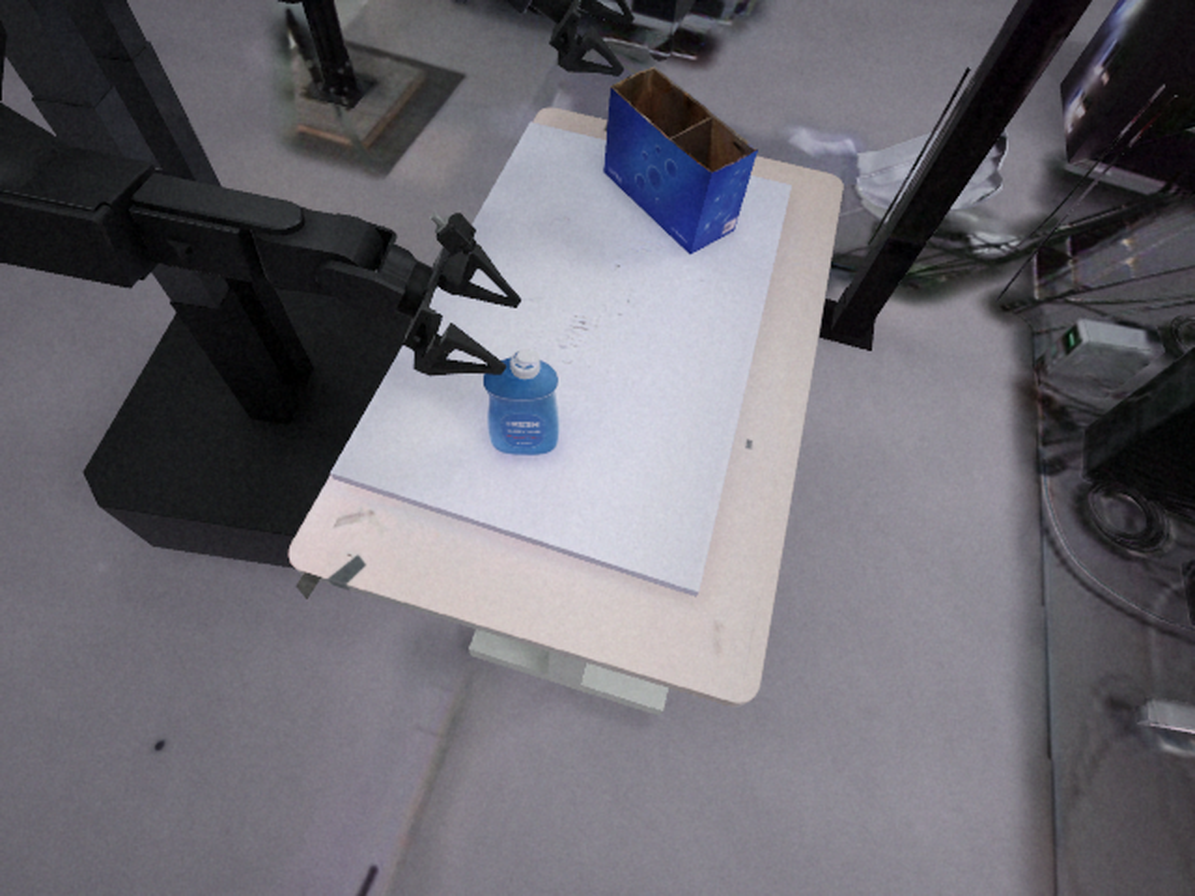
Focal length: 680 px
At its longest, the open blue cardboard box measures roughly 28.0 centimetres.
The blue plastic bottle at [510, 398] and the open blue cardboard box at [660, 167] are 51.5 centimetres apart.
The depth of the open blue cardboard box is 107.4 centimetres.
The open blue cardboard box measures 18.8 centimetres across.
